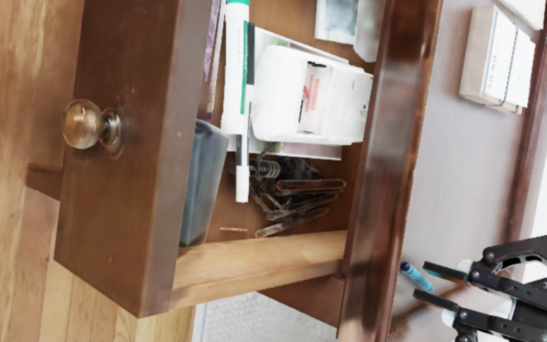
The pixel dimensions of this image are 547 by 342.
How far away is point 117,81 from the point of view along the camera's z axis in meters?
0.256

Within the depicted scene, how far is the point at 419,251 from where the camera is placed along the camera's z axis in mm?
409

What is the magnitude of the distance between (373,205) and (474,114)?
0.200m

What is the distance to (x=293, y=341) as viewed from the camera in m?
1.466

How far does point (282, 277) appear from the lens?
32.1cm

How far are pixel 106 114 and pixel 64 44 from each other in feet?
2.056

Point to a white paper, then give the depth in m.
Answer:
[494,82], 0.418 m

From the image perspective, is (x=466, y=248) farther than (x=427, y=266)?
Yes

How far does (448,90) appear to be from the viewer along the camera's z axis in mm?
398

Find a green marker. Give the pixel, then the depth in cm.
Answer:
(236, 24), 32.3 cm

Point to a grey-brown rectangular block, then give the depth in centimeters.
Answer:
(474, 41), 40.5 centimeters

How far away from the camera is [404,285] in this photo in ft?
1.297

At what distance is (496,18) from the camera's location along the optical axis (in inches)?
15.64

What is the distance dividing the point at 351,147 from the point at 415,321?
0.188m

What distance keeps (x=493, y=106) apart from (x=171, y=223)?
1.247ft

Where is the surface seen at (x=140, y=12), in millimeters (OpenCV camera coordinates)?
(-72, -85, 244)

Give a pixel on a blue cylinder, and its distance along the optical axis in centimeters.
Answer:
(406, 265), 37.7 centimeters

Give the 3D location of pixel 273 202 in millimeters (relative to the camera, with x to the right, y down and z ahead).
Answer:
(0, 28, 396)

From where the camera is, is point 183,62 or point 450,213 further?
point 450,213

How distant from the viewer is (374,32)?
0.454 m

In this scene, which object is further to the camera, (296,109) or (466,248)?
(466,248)
